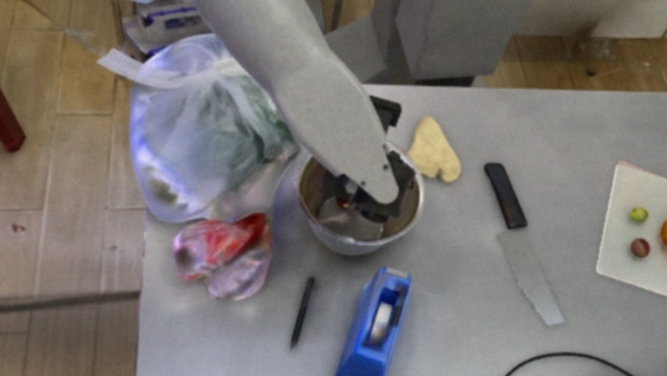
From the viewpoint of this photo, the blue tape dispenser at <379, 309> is 1.0 m away.
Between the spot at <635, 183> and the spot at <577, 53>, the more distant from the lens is the spot at <577, 53>.
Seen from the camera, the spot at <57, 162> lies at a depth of 2.1 m.
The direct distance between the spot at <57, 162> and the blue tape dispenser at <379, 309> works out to 1.4 m.
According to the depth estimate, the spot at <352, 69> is 1.8 m from the camera.
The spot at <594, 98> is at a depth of 1.4 m.
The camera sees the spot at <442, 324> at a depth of 1.1 m.
